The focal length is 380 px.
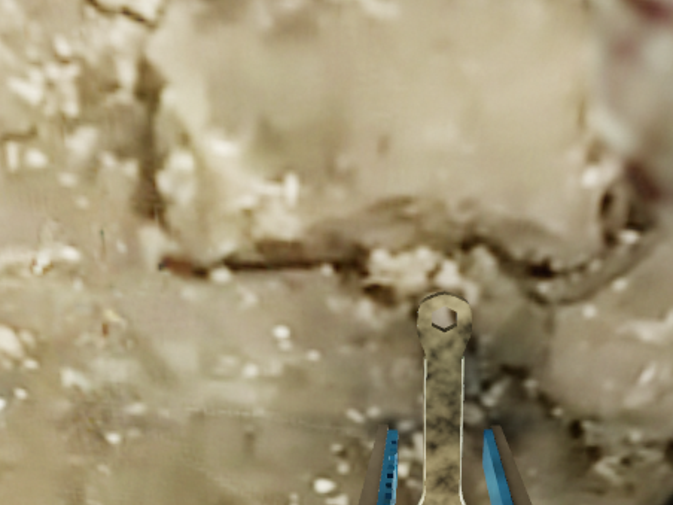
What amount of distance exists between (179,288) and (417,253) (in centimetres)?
8.6

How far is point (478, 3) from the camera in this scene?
10.4 centimetres

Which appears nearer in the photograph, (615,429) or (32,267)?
(615,429)

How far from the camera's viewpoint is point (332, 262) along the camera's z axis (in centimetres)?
13.8

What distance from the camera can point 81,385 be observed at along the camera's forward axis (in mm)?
176

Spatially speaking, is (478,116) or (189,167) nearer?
(478,116)

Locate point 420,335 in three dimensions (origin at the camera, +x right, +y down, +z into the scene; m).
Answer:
(0.033, 0.029, 0.134)

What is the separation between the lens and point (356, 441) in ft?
0.515

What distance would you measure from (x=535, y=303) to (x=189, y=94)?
134mm

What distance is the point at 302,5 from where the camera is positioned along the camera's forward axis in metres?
0.118

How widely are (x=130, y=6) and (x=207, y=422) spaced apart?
146 mm

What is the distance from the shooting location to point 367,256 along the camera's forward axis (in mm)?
135

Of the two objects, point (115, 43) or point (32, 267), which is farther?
point (32, 267)

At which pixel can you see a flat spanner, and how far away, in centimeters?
(442, 501), 15.1 centimeters

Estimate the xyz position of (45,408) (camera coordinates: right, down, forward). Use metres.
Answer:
(-0.106, 0.060, 0.183)

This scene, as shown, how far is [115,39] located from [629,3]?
0.511ft

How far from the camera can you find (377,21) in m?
0.113

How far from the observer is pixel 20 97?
14.7 centimetres
